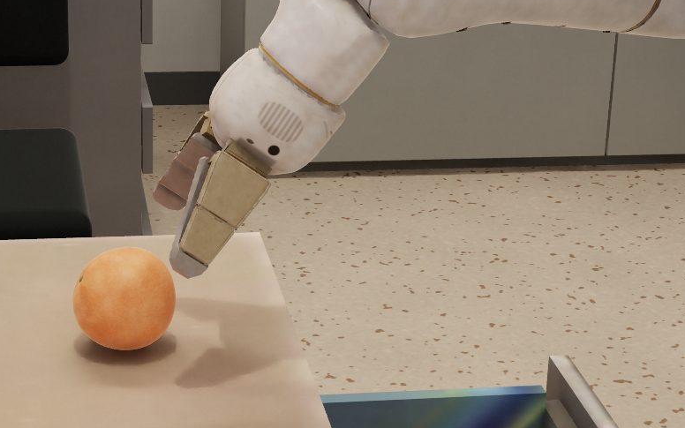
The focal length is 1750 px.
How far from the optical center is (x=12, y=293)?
144.6 cm

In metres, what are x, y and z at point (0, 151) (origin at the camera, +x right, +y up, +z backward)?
(-0.537, 0.098, -2.753)

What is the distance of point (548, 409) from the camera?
5.375 ft

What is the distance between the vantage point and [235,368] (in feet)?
4.358

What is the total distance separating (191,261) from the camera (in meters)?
1.254

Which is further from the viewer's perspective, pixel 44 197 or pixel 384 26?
pixel 44 197

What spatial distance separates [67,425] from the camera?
123.2cm

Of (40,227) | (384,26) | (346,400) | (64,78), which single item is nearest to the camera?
(384,26)

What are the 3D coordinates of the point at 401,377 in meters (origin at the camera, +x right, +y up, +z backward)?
(0.107, -0.299, -3.212)

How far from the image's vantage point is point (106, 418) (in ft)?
4.082

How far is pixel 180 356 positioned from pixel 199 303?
103 mm

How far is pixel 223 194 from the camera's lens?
126.0 cm

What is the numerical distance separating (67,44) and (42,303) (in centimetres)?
150.6

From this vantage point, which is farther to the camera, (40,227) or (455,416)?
(40,227)

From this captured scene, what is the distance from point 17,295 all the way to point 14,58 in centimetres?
147.5

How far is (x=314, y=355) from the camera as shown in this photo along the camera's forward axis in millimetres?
3287

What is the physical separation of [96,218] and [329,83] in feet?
6.655

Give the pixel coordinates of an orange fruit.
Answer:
(124,289)
